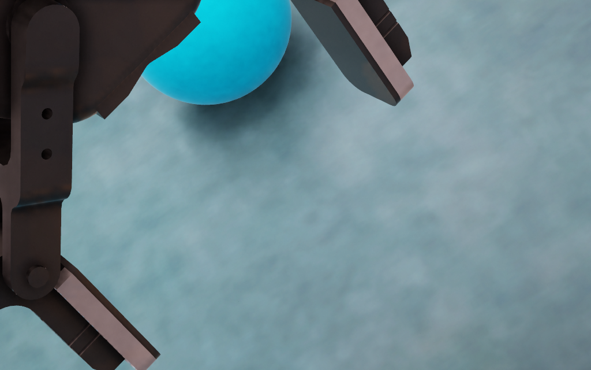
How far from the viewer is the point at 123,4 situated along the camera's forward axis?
13.27 inches

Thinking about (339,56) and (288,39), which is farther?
(288,39)

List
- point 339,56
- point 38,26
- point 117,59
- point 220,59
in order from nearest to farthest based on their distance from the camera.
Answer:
point 38,26 < point 117,59 < point 339,56 < point 220,59

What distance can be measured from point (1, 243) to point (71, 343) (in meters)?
0.031

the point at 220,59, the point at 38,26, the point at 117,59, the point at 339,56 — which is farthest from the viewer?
the point at 220,59

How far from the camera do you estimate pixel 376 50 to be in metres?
0.380

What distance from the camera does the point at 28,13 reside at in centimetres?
31.8

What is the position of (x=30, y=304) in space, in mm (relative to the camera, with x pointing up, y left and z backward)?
(-27, 60, -353)

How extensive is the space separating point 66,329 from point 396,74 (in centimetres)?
10.2

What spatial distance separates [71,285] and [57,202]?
22 mm

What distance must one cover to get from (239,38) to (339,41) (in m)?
0.156

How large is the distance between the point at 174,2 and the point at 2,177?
2.12 inches

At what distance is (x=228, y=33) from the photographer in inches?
21.07

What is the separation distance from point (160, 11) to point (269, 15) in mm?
203

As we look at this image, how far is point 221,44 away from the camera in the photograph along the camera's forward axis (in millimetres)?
536

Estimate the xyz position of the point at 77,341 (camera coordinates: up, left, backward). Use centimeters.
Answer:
(-3.6, 5.1, -36.4)

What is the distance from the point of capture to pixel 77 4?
0.331 meters

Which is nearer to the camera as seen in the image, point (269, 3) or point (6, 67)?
point (6, 67)

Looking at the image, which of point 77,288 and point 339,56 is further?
point 339,56

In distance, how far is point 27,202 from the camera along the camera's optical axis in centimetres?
33.4

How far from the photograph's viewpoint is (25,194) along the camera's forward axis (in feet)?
1.089

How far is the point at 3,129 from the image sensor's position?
0.355m

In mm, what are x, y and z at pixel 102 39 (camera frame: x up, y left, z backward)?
(32, 42, -337)
